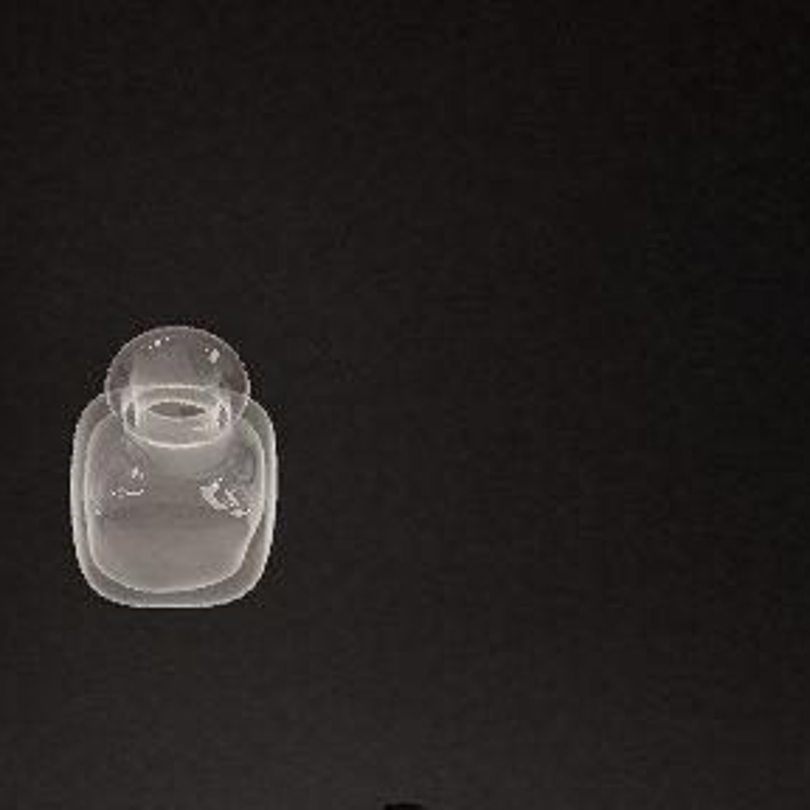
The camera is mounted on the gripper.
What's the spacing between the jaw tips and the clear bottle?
2.9 centimetres.
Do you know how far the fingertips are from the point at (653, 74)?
6.3 centimetres.
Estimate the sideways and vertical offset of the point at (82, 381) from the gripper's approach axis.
Left by 0.8 centimetres, up by 2.4 centimetres.
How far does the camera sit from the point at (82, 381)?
12.5 centimetres.
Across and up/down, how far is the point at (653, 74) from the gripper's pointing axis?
Right by 3.0 centimetres, up by 5.4 centimetres.
